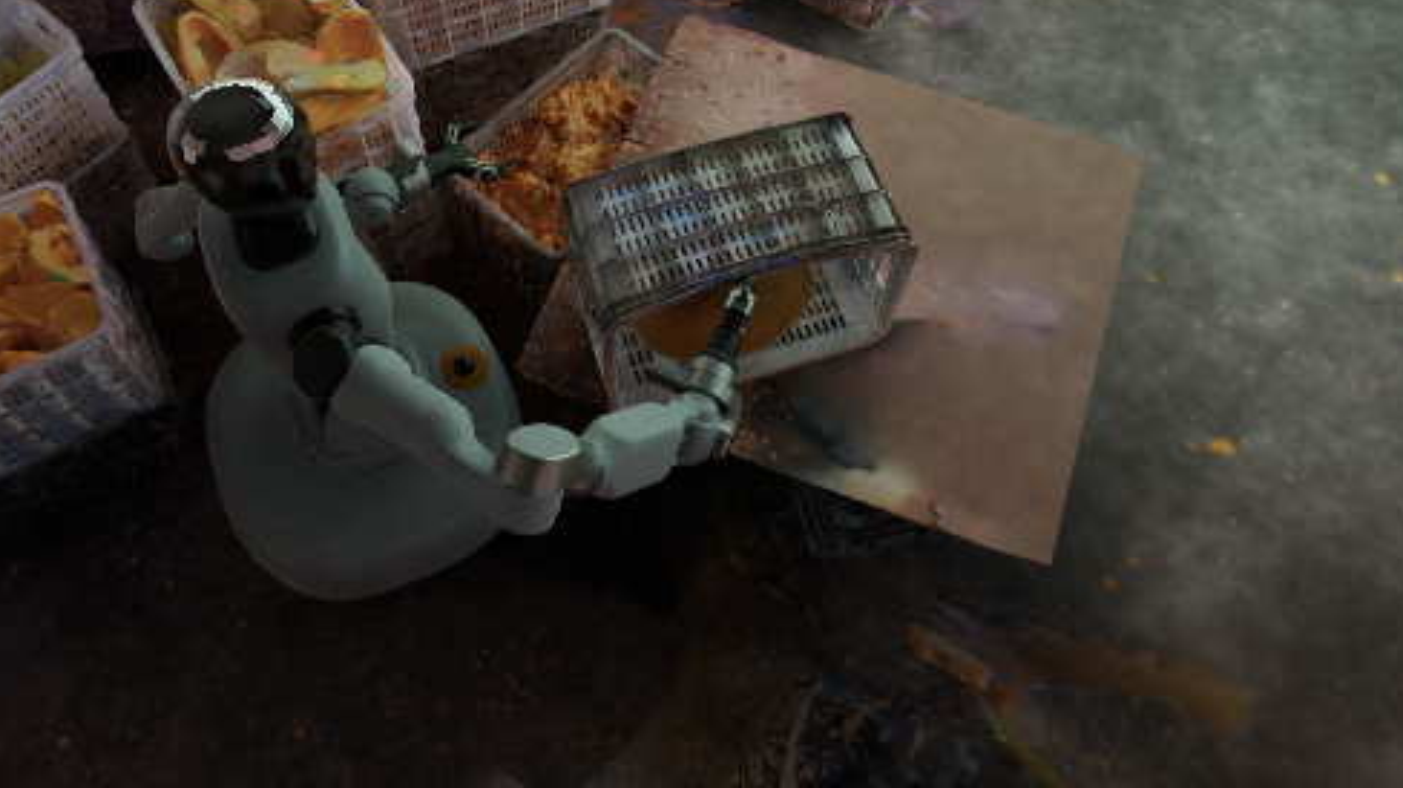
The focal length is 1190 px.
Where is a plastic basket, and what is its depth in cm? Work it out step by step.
Position in the image: (608, 266)
Endpoints: (581, 301), (896, 211)
Span in pixels = √((896 − 581)² + (301 − 211)²) = 328 px
Physical span ≈ 53.3 cm
Distance from the camera = focal length × physical span ÷ span in pixels = 1190 × 53.3 ÷ 328 = 193.4 cm
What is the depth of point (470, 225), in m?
2.596
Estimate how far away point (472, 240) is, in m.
2.655
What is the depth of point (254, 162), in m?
1.449
